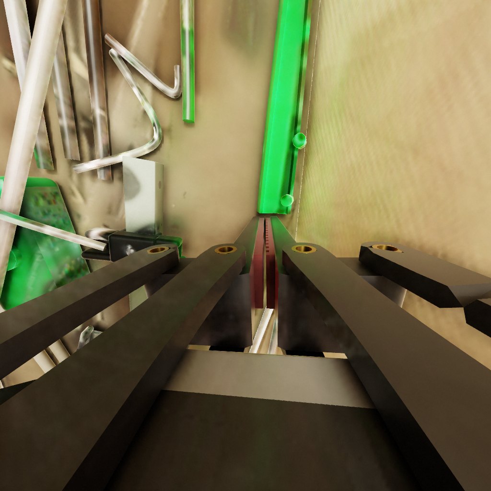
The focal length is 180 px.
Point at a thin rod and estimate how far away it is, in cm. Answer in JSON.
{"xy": [60, 74], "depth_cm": 8.4}
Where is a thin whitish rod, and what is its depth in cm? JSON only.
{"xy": [45, 53], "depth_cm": 6.5}
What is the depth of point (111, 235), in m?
0.092
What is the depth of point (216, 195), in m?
0.116
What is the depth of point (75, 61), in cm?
8.7
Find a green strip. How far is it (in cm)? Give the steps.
Position in the image: (273, 159)
Endpoints: (267, 104), (302, 108)
Apparent span = √((302 - 267)² + (108 - 104)²) = 35 px
Physical span ≈ 1.9 cm
Distance = focal length × physical span / apparent span = 180 × 1.9 / 35 = 9.8 cm
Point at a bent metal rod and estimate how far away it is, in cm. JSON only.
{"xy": [149, 109], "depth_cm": 9.3}
